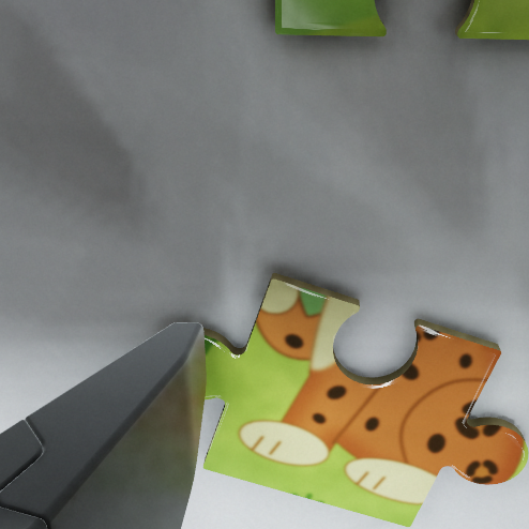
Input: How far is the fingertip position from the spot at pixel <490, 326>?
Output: About 2.8cm.
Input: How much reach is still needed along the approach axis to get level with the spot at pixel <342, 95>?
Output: 1.8cm.
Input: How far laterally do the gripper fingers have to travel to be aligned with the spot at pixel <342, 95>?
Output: My estimate is 0.5cm to the left.
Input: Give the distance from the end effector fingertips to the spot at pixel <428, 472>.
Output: Roughly 3.9cm.
